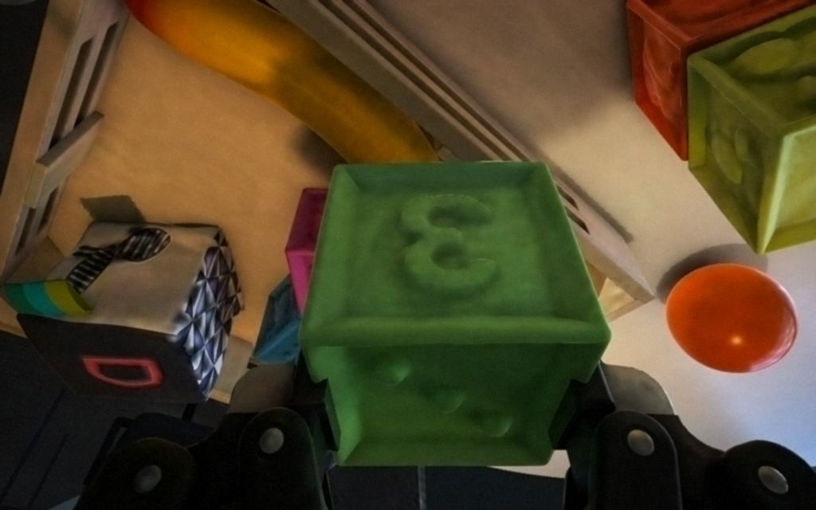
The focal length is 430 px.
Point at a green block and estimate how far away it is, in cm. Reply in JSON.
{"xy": [402, 265], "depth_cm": 8.6}
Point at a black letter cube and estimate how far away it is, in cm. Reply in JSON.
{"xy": [190, 300], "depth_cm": 23.5}
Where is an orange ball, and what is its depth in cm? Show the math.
Position in the image: (759, 311)
Edge pixels: (731, 263), (731, 372)
Size in pixels = 372 − 263 = 109 px
Actual size ≈ 7.0 cm
Distance = focal length × actual size ÷ size in pixels = 430 × 7.0 ÷ 109 = 27.6 cm
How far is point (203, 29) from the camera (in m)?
0.16
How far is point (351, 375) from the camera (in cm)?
8.6
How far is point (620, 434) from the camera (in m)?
0.07
